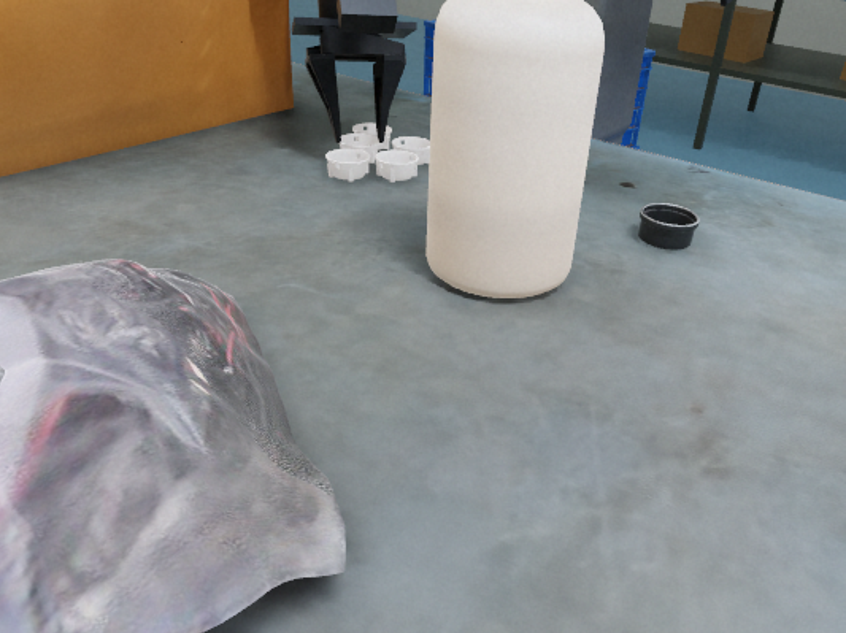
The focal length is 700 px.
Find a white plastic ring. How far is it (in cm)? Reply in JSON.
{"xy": [354, 168], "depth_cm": 61.1}
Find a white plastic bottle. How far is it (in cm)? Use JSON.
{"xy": [478, 168], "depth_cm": 41.1}
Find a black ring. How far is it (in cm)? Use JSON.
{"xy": [672, 221], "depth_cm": 57.8}
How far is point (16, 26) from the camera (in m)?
0.519
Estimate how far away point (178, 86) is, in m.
0.658
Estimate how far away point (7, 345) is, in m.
0.278
